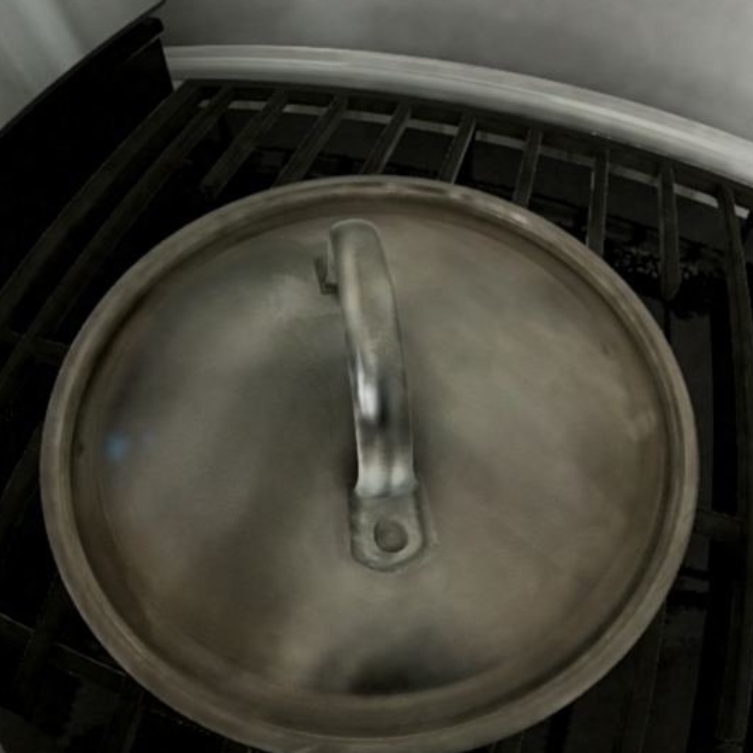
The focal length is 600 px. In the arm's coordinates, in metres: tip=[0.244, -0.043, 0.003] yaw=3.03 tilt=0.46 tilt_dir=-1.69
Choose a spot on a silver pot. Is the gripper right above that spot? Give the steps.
Silver pot: pixel (295, 204)
Going straight down, the gripper lands at: (383, 747)
Offset right in the picture ≈ -0.033 m
Offset up in the picture ≈ 0.178 m
Picture right, in the arm's axes = (cos(yaw), sin(yaw)) = (cos(3.03), sin(3.03)) = (-0.994, 0.111)
Picture up, in the arm's axes = (-sin(yaw), cos(yaw)) = (-0.111, -0.994)
Move = offset right × picture right + offset up × picture up = -0.033 × (-0.994, 0.111) + 0.178 × (-0.111, -0.994) = (0.013, -0.181) m
Target = tip + move = (0.244, -0.043) + (0.013, -0.181) = (0.257, -0.224) m
Length of the move = √(0.013² + (-0.181)²) = 0.181 m
Lined up (within 0.02 m)? 0.181 ≥ 0.02, so no
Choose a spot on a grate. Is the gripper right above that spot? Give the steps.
Grate: pixel (26, 695)
Going straight down, the gripper lands at: (383, 747)
Offset right in the picture ≈ -0.156 m
Offset up in the picture ≈ 0.008 m
Picture right, in the arm's axes = (cos(yaw), sin(yaw)) = (cos(3.03), sin(3.03)) = (-0.994, 0.111)
Picture up, in the arm's axes = (-sin(yaw), cos(yaw)) = (-0.111, -0.994)
Move = offset right × picture right + offset up × picture up = -0.156 × (-0.994, 0.111) + 0.008 × (-0.111, -0.994) = (0.154, -0.025) m
Target = tip + move = (0.244, -0.043) + (0.154, -0.025) = (0.398, -0.068) m
Length of the move = √(0.154² + (-0.025)²) = 0.156 m
Lined up (within 0.02 m)? 0.156 ≥ 0.02, so no
